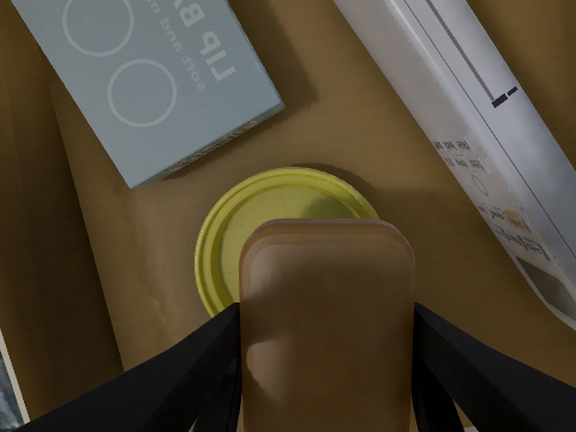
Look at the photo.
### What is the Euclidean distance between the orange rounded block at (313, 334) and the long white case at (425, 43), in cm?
About 6.8 centimetres.

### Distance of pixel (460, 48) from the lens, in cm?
About 8.8 centimetres.

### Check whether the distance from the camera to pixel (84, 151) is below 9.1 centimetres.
No.

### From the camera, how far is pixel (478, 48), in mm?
About 88 millimetres.

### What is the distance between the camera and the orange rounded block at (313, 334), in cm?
About 10.0 centimetres.

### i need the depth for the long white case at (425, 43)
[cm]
About 8.8 centimetres.

